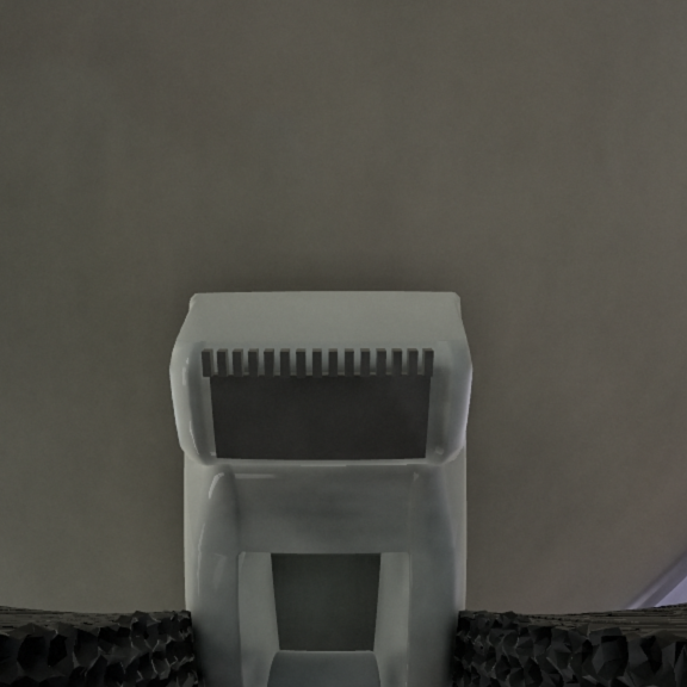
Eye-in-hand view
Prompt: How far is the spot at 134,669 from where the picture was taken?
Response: 4 cm

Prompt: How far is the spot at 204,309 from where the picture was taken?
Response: 7 cm

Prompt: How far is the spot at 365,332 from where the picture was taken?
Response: 5 cm

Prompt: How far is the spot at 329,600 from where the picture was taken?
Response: 9 cm

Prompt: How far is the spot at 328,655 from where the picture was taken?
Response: 7 cm

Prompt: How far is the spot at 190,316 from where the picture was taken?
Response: 6 cm

